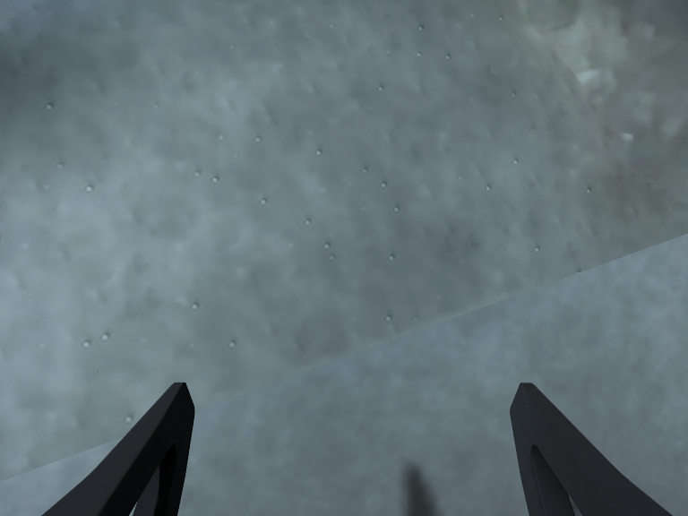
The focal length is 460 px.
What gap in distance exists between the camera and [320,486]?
1.077ft

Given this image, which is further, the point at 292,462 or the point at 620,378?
the point at 620,378

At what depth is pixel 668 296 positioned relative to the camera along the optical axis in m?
0.406

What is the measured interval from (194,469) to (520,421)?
263 mm

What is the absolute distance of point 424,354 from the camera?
35.7cm

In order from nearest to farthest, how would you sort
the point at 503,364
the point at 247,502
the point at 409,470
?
the point at 247,502 → the point at 409,470 → the point at 503,364

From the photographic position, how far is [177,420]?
0.383 ft

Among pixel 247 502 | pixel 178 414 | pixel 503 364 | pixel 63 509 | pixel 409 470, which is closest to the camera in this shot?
pixel 63 509

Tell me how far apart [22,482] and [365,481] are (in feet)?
0.742

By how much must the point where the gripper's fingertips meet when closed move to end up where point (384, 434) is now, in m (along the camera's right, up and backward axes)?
(0.028, -0.093, -0.216)

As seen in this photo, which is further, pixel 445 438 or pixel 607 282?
pixel 607 282

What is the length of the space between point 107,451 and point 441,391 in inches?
9.42

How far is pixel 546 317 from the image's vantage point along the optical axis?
1.250ft

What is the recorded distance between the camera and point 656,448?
383 mm

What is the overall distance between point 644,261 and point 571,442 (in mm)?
378

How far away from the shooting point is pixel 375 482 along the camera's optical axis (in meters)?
0.336

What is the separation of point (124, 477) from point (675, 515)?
45.9 cm

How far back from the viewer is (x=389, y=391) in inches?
13.68

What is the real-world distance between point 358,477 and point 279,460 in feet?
0.193

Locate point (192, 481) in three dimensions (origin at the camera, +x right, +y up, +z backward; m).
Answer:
(-0.104, -0.152, -0.313)

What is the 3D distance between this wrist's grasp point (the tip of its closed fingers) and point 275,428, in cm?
22.4

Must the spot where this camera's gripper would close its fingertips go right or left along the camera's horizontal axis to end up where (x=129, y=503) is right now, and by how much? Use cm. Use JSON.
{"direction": "left", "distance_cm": 4.6}

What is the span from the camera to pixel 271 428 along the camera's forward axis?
0.328 meters

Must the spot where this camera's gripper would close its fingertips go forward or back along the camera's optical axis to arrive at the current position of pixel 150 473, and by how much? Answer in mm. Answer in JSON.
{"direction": "back", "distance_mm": 25}

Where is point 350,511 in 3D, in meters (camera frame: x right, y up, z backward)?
(0.005, -0.182, -0.330)

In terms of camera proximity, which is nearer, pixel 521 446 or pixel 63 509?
pixel 63 509

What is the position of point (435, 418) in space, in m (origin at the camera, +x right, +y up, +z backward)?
(0.070, -0.123, -0.351)
